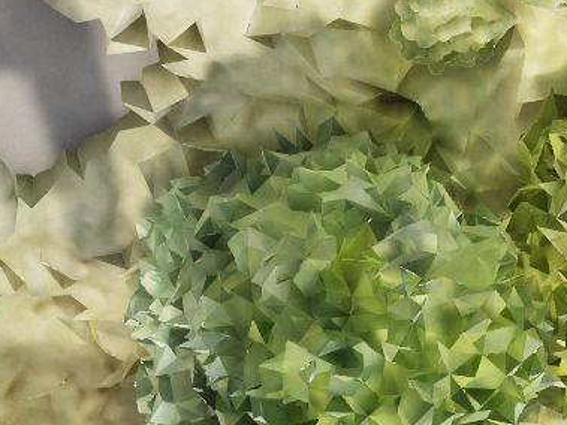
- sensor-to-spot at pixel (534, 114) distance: 10.2 cm
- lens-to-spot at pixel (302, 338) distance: 9.1 cm
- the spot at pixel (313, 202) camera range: 9.9 cm
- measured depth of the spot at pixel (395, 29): 9.6 cm
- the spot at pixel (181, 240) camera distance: 11.0 cm
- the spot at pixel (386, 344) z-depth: 8.8 cm
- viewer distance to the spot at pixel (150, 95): 11.0 cm
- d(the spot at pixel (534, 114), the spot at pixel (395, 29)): 1.7 cm
